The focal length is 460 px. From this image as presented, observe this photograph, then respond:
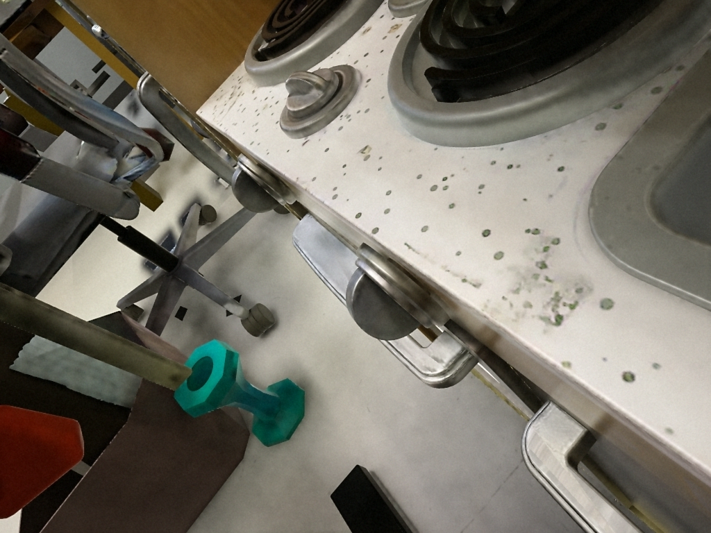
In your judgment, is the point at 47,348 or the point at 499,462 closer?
the point at 499,462

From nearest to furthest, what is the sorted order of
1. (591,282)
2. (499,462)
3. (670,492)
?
1. (591,282)
2. (670,492)
3. (499,462)

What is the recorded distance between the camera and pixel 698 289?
0.334ft

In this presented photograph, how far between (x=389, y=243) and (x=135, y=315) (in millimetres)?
1512

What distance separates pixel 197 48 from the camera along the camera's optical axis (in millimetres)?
384

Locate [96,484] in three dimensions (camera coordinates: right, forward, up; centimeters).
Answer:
(-42.1, 75.5, -35.5)

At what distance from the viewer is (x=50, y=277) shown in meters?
0.933

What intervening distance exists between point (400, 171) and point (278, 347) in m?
0.912

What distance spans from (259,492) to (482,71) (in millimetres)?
884

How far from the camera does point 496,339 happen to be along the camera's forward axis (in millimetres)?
180

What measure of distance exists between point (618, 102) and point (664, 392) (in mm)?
93

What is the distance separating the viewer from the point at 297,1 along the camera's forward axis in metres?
0.354

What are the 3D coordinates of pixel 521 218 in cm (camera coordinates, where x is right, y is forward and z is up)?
(5.1, 14.3, 1.5)

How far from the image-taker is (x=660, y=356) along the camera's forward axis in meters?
0.101

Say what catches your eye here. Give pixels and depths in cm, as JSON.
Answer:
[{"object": "chair", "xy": [82, 193], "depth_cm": 82.7}, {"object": "hob knob", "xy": [321, 86], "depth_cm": 24.9}, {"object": "oven knob", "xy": [376, 313], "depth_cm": 22.6}]

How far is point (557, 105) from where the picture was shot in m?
0.149

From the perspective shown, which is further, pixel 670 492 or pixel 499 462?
pixel 499 462

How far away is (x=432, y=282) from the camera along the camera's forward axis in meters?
0.152
